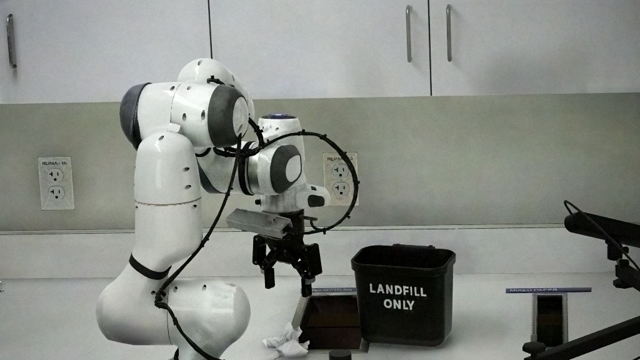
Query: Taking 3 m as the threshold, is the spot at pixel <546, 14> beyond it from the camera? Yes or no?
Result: Yes
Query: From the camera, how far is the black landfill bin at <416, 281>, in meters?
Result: 4.27
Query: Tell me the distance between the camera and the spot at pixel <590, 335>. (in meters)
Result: 3.42
